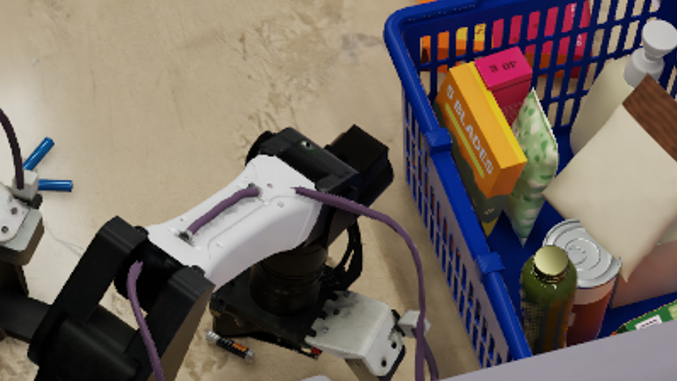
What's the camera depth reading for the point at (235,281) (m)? around 2.80 m
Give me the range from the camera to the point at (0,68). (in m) around 3.06 m
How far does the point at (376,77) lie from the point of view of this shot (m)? around 3.09 m
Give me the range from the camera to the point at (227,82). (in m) around 3.07 m
